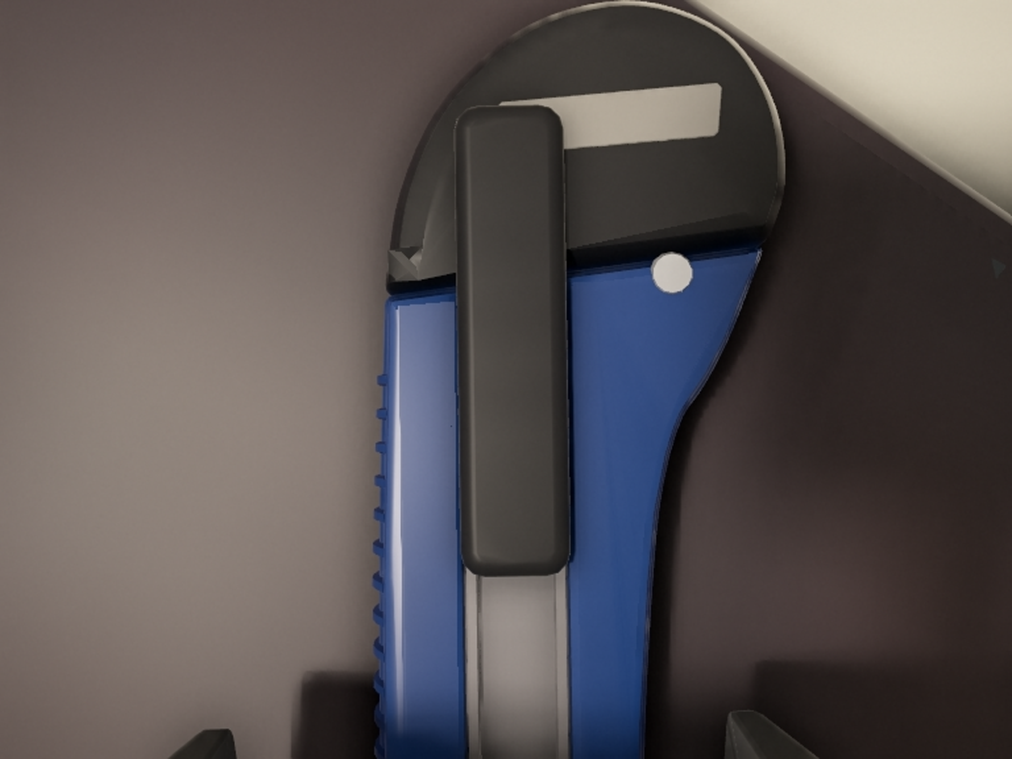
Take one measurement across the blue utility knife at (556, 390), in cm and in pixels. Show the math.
Real size ≈ 3.2 cm
Opposite edges: (383, 347), (680, 421)
Size in pixels = √((680 - 383)² + (421 - 347)²) = 306 px
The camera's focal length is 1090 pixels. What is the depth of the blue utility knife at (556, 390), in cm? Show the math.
Depth = focal length · real size / size in pixels = 1090 · 3.2 / 306 = 11.4 cm
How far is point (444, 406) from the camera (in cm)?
11.3
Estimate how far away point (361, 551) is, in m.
0.127
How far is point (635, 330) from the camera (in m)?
0.113
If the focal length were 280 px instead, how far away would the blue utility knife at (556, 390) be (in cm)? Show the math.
Depth = focal length · real size / size in pixels = 280 · 3.2 / 306 = 2.9 cm
